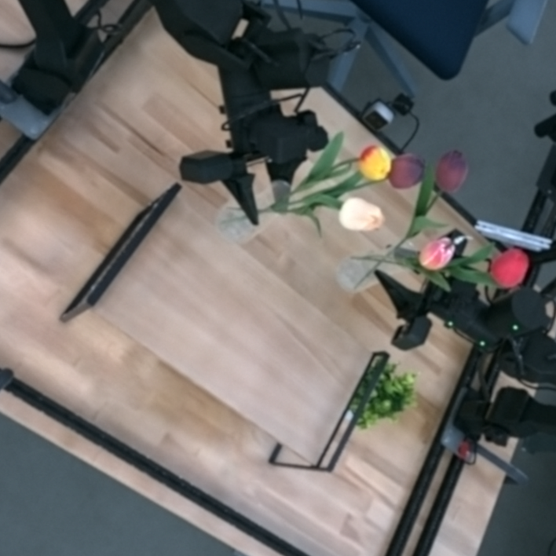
Prompt: how far behind the wooden shelf @ [245, 305], depth-wise, is pixel [373, 541]?
Response: 19.7 centimetres

Prompt: Check whether the distance from the camera to the purple tulip flower @ [409, 165] is below 100 centimetres. Return a boolean.
Response: True

Prompt: how far is the peach tulip flower @ [356, 212] from the dark red tulip flower @ [452, 177] in real life
Response: 16.1 centimetres

Prompt: Work out how far the green plant @ [374, 409] is from the camera's viewpoint.
Response: 108.2 centimetres

Prompt: What's the difference between how far pixel [140, 1] is and how far the peach tulip flower @ [356, 212] is from the camera?
Response: 35.7 centimetres

Prompt: How long would a straight line from the wooden shelf @ [245, 305] to the green plant @ [374, 409] be?
Response: 28.0 centimetres

Prompt: What's the 3D distance the purple tulip flower @ [409, 165] to pixel [373, 541]?
Response: 72.2 centimetres

Prompt: Which of pixel [430, 246] and pixel [136, 476] is the camera farther from?
Response: Pixel [136, 476]

